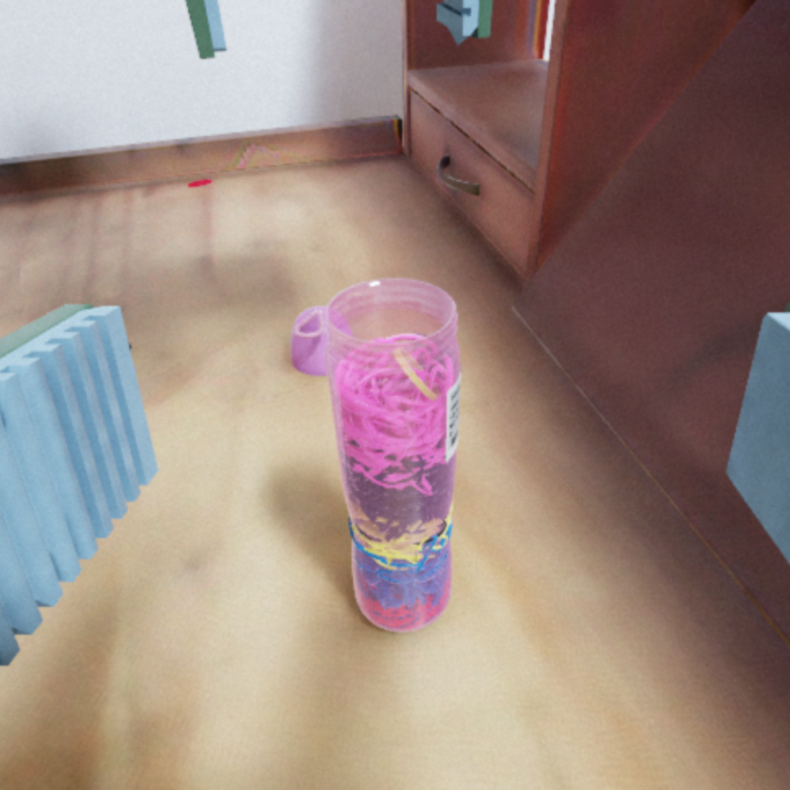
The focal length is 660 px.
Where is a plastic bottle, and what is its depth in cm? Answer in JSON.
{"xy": [381, 416], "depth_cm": 16.5}
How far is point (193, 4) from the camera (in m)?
0.149
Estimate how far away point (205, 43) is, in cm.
15.5
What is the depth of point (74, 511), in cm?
7.3
